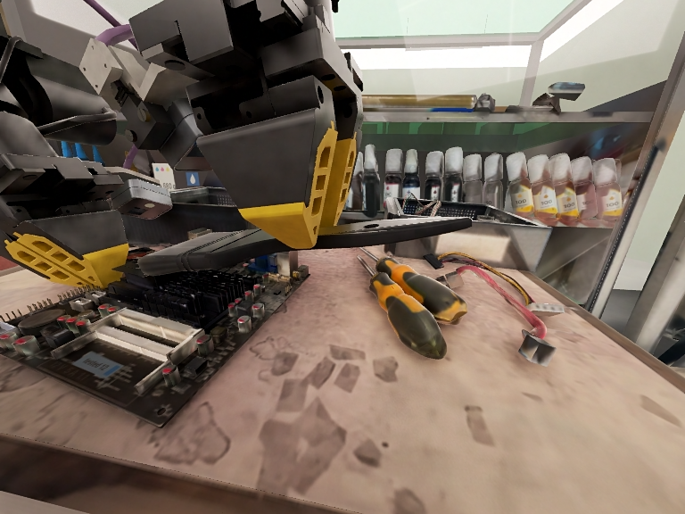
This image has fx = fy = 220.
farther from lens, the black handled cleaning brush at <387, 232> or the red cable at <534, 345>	the red cable
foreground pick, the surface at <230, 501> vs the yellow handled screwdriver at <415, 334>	the surface at <230, 501>
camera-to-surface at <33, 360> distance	0.135 metres
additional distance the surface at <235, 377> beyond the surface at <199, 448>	0.034 metres
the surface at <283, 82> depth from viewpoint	0.092 metres
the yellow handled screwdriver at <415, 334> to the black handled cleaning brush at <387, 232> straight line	0.078 metres
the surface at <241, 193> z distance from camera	0.105 metres
